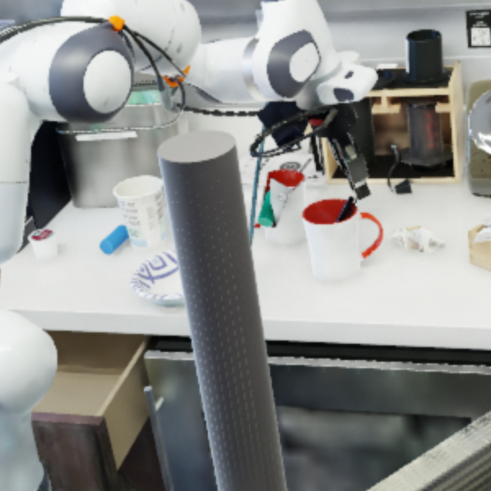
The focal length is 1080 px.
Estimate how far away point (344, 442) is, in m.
1.69
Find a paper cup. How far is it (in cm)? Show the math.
Pixel: (133, 200)
Opposite edges: (137, 176), (141, 250)
Span in pixels = √((141 - 137)² + (250 - 176)²) = 74 px
Real span ≈ 13.3 cm
Distance from the camera = focal length × real span / span in pixels = 1080 × 13.3 / 74 = 194.1 cm
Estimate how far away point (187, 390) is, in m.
1.72
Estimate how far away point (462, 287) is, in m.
1.68
